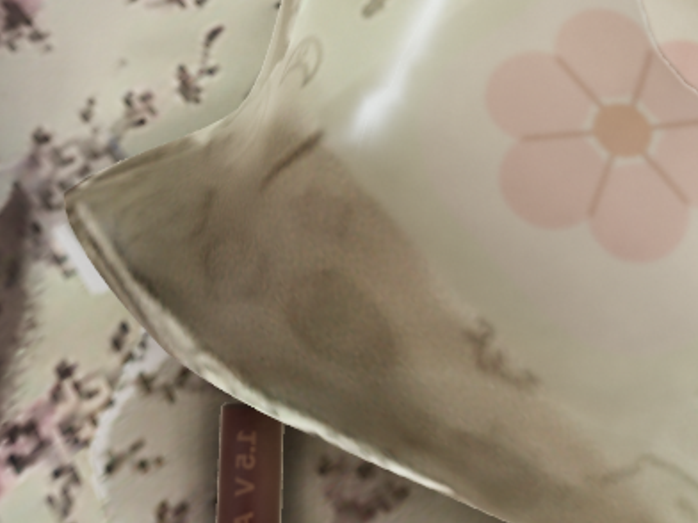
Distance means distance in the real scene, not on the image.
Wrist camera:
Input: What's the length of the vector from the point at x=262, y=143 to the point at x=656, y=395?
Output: Approx. 5.5 cm
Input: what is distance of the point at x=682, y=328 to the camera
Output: Approx. 10.4 cm
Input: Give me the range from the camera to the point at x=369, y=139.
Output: Approx. 10.5 cm
